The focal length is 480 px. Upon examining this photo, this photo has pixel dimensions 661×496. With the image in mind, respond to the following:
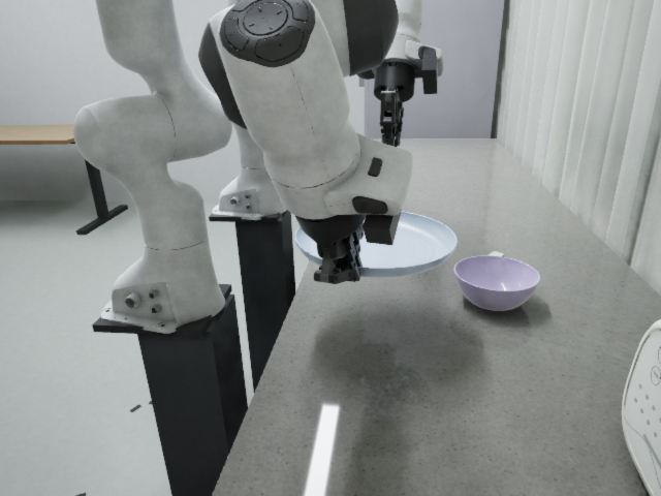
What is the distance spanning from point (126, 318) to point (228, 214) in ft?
1.940

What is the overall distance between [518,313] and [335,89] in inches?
22.42

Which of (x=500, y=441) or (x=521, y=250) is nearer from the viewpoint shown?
(x=500, y=441)

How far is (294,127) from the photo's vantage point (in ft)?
1.178

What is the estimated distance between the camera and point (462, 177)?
1.583m

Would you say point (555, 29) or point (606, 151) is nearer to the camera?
point (606, 151)

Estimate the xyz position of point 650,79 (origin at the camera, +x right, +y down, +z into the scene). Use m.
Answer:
(0.596, -0.315, 0.895)

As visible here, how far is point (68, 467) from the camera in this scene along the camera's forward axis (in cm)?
157.0

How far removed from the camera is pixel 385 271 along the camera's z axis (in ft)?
1.962

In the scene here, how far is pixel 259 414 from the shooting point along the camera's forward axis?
584mm

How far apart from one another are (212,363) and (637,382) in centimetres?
66.0

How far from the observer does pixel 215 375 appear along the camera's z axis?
0.888 metres

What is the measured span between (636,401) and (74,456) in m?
1.712

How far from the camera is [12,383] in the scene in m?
1.978

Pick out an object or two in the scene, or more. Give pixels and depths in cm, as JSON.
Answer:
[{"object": "purple bowl", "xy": [509, 284], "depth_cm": 83.8}]

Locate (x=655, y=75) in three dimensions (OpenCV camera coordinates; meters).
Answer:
(0.595, -0.315, 0.879)

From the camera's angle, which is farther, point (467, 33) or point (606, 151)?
point (467, 33)

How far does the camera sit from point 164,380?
90.6 cm
